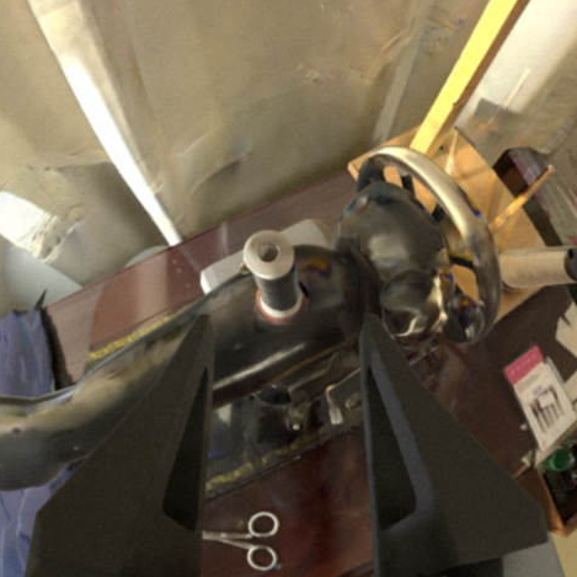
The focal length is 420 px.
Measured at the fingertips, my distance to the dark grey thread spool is 0.03 metres.
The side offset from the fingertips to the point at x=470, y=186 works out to 0.22 metres to the right.
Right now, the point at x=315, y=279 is 0.09 metres from the gripper tips.
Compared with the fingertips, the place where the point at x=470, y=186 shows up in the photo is higher.
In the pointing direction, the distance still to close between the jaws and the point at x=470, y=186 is 0.30 metres.
